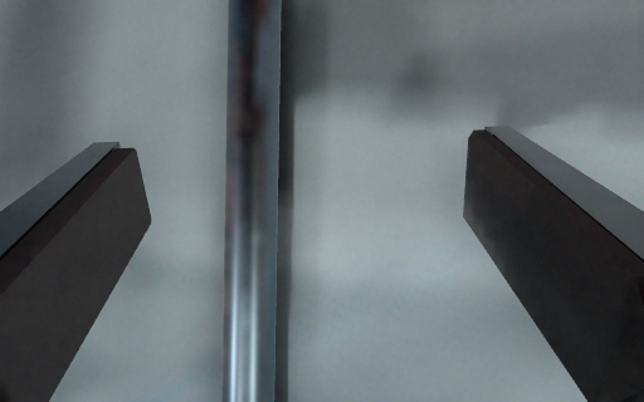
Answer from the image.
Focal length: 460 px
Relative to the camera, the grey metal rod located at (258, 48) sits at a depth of 0.10 meters.
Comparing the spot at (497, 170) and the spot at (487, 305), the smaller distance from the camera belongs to the spot at (497, 170).
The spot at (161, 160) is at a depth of 0.12 meters.
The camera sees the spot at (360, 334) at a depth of 0.11 meters.
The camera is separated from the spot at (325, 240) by 0.11 meters.
